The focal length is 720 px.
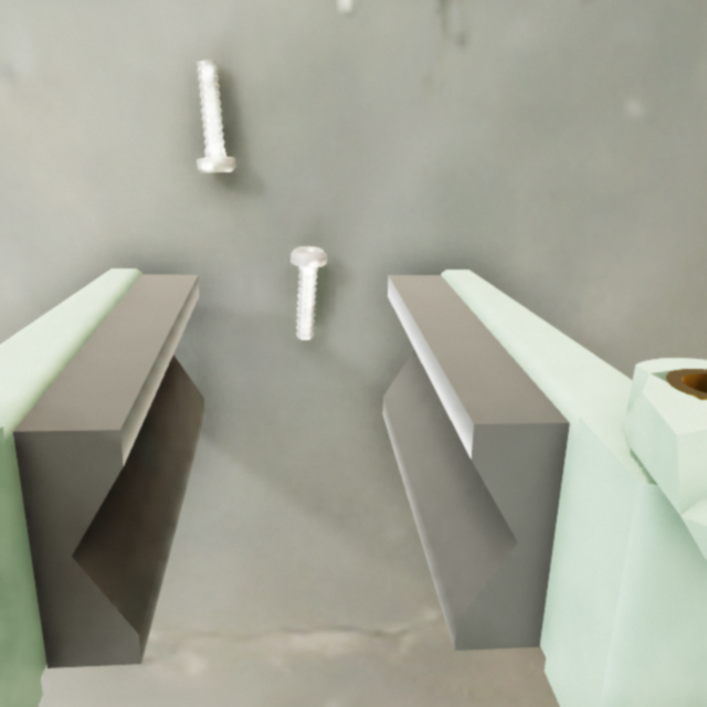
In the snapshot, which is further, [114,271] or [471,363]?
[114,271]

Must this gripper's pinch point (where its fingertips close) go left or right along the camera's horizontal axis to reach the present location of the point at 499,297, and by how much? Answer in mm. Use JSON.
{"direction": "right", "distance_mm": 26}

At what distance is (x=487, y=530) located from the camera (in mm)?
64

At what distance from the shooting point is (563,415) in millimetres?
57

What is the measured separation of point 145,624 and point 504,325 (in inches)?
1.77

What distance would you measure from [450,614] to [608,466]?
0.075 ft

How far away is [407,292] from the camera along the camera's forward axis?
0.092 m

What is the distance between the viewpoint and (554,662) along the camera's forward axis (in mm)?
59

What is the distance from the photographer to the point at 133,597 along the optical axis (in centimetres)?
6.1

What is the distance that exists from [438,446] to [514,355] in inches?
0.66

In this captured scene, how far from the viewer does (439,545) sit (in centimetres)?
7.0

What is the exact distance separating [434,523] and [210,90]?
6.4 cm

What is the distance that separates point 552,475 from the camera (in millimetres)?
57

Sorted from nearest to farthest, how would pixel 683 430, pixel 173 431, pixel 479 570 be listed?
1. pixel 683 430
2. pixel 479 570
3. pixel 173 431

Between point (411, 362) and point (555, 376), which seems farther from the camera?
point (411, 362)

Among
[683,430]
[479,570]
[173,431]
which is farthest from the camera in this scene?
[173,431]

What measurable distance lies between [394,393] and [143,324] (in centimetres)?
4.0

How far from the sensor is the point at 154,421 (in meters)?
0.084

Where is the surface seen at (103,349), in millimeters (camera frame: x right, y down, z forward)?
(-24, 0, 69)

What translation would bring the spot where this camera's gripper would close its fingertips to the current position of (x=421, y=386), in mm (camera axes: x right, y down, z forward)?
(17, 5, -7)

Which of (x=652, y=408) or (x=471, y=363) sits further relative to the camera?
(x=471, y=363)

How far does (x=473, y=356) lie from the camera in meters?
0.070

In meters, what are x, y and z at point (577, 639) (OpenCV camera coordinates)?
(0.017, 0.021, 0.054)

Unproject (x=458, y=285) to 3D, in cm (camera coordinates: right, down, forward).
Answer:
(1.4, -0.9, 9.4)

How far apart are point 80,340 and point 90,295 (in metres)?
0.015

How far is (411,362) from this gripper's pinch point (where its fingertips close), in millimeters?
17
